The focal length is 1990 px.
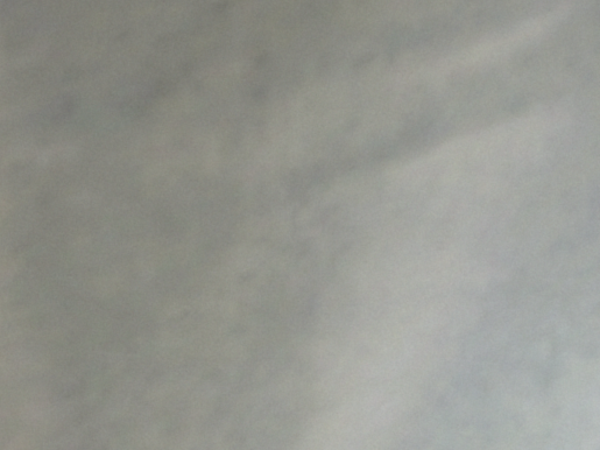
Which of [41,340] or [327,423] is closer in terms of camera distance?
[41,340]

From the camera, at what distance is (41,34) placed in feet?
0.777

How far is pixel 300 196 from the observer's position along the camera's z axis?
27.1 cm

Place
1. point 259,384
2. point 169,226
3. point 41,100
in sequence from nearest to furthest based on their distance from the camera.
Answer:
point 41,100 → point 169,226 → point 259,384

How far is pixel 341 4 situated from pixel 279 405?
0.211 ft

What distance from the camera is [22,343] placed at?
260 mm

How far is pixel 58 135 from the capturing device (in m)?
0.246

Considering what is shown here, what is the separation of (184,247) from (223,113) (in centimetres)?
2.0

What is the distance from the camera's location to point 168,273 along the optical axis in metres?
0.266

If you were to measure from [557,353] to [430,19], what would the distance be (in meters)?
0.072

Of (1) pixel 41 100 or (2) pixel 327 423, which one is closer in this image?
(1) pixel 41 100

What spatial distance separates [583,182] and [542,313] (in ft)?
0.075

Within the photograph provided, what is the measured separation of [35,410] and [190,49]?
55 mm

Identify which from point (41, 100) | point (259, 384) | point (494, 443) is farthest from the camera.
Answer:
point (494, 443)

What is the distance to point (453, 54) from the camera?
0.273 metres

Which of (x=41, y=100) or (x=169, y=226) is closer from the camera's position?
(x=41, y=100)

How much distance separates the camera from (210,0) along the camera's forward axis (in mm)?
246

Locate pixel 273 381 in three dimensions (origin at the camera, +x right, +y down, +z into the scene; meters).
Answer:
(-0.004, 0.023, 0.287)

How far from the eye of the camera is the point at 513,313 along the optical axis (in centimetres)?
30.7

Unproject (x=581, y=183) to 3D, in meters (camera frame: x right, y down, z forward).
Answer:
(0.043, -0.006, 0.301)

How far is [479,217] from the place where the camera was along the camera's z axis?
0.961ft

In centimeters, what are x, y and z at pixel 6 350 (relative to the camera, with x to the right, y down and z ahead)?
(-3.8, 1.6, 25.9)
